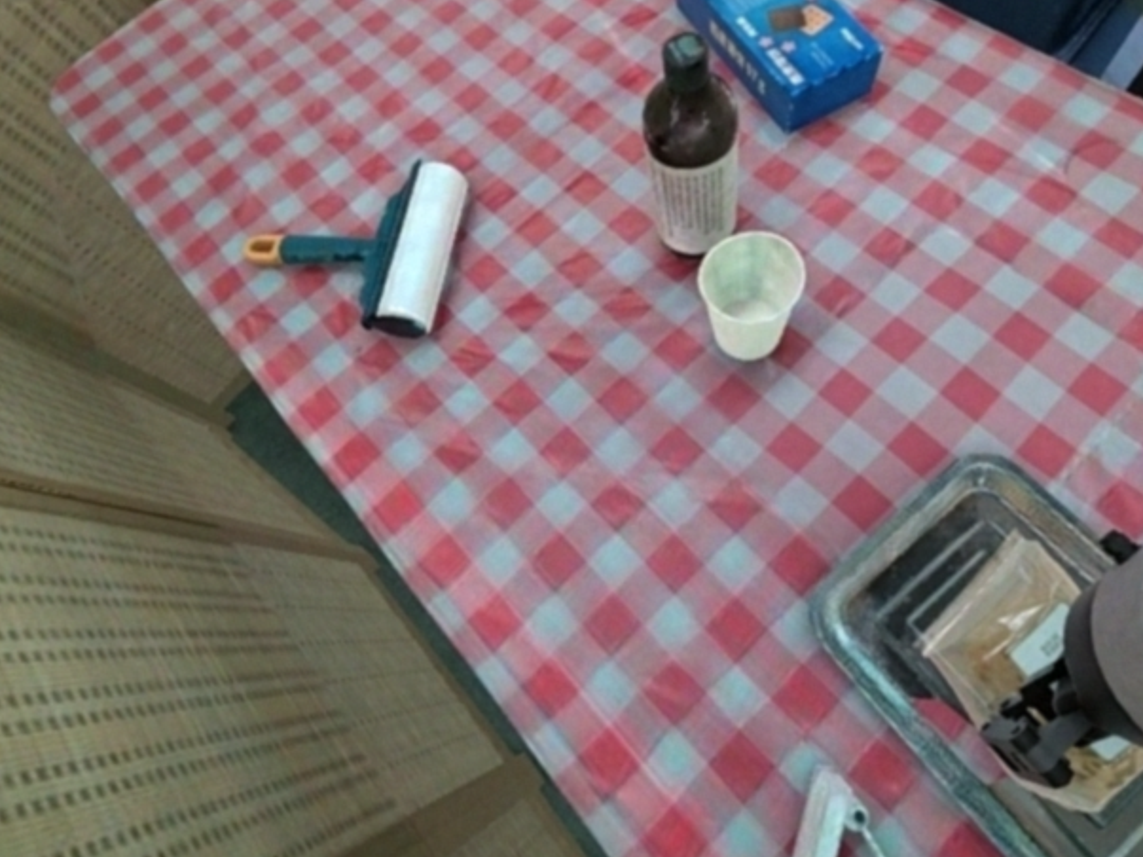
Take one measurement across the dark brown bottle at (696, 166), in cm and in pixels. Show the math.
Physical span ≈ 6.4 cm
Edges: (648, 166), (737, 166)
Span in the image = 737 - 648 = 89 px
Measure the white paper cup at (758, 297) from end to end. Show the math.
Physical span ≈ 9.4 cm
Edges: (737, 235), (775, 347)
Span in the image = √((775 - 737)² + (347 - 235)²) = 118 px
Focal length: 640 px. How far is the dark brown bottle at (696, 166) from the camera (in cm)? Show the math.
Depth = focal length × physical span / span in the image = 640 × 6.4 / 89 = 46.0 cm
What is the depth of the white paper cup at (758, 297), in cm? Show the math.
Depth = focal length × physical span / span in the image = 640 × 9.4 / 118 = 51.0 cm
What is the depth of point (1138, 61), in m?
0.979
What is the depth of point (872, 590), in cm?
43.4
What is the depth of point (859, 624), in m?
0.427
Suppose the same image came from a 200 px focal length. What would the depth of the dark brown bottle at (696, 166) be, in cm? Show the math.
Depth = focal length × physical span / span in the image = 200 × 6.4 / 89 = 14.4 cm
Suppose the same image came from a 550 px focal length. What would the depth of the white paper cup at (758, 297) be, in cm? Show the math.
Depth = focal length × physical span / span in the image = 550 × 9.4 / 118 = 43.8 cm
